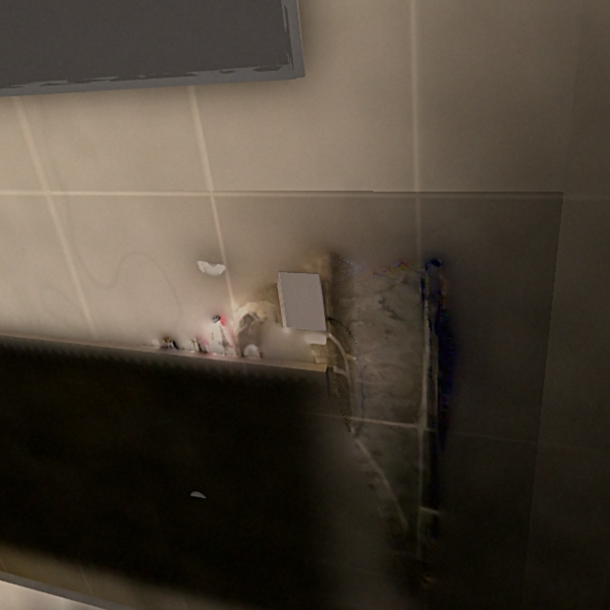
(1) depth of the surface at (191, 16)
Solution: roughly 869mm
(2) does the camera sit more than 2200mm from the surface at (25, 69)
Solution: nope
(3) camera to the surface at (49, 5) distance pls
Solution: roughly 908mm
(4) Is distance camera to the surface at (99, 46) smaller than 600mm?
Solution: nope
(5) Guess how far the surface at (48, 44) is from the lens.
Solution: roughly 945mm
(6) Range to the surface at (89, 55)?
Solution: roughly 939mm
